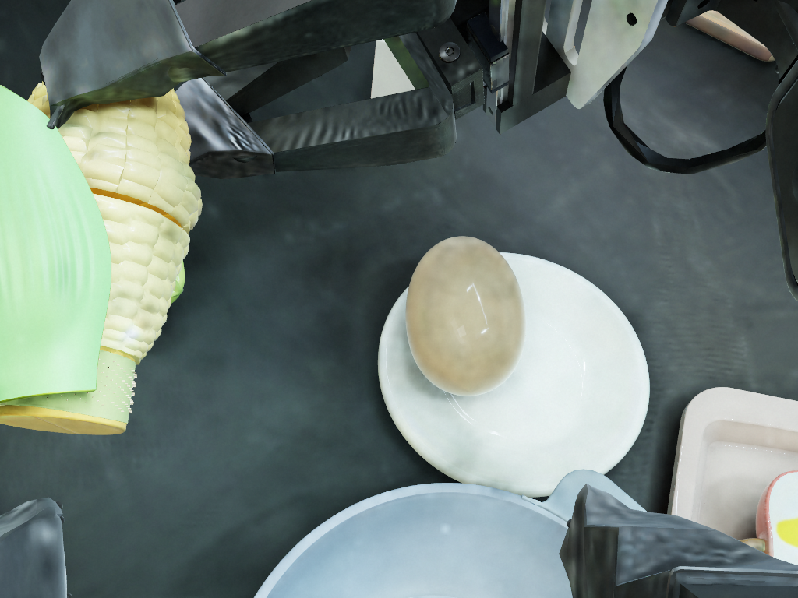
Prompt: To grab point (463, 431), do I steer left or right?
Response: right

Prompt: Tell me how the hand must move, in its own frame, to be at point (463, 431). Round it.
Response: right 3 cm; down 9 cm; forward 19 cm

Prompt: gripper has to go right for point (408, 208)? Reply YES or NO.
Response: YES

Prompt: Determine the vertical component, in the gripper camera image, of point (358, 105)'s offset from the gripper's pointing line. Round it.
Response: up 3 cm

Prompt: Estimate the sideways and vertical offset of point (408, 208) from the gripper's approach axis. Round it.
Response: right 1 cm; down 4 cm

